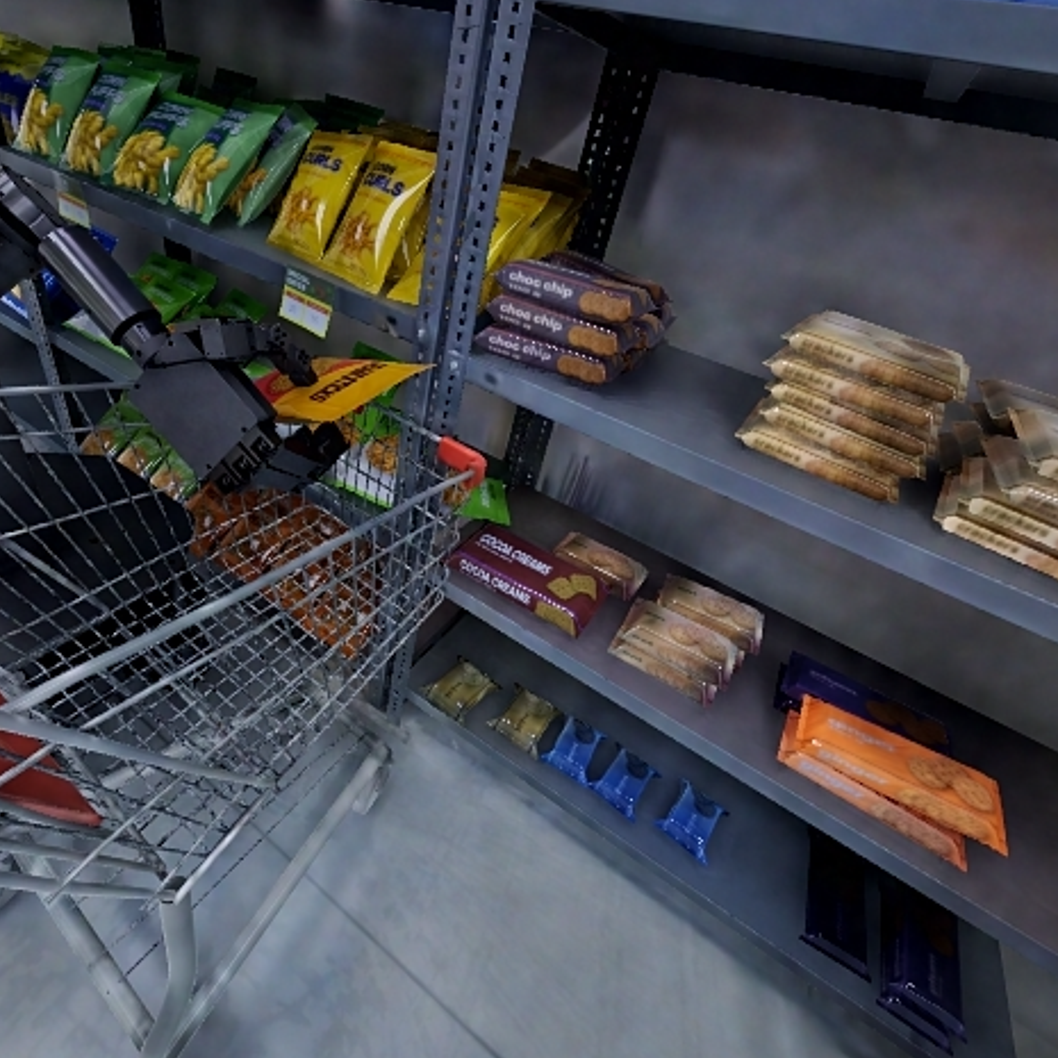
1. how long the green corn snack packet located at (237, 149) is?
approx. 22.8 cm
2. Which one is more distant from the lens: the biscuit pack located at (665, 624) or the cracker pack located at (865, 356)?
the biscuit pack
3. How far does the biscuit pack located at (665, 624) sit from the green corn snack packet located at (237, 149)?
approx. 100.6 cm
